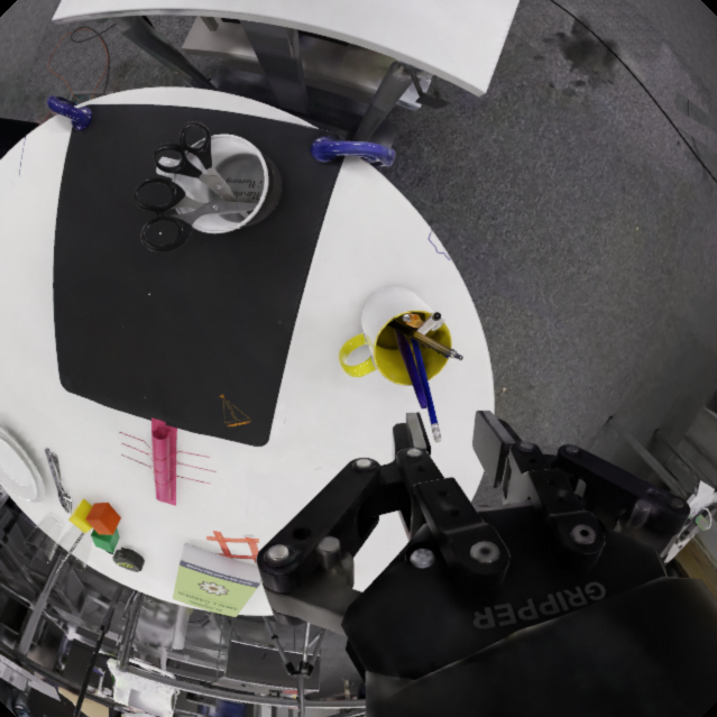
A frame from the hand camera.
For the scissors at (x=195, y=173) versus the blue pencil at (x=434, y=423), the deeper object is the blue pencil.
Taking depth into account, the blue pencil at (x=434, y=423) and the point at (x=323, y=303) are 0.193 meters apart.
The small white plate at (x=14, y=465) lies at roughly 0.458 meters from the camera.
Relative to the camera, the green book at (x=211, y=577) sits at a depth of 0.579 meters.
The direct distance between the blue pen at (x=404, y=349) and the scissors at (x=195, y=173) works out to 0.272 meters.
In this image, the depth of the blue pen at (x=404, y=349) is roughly 0.367 meters.
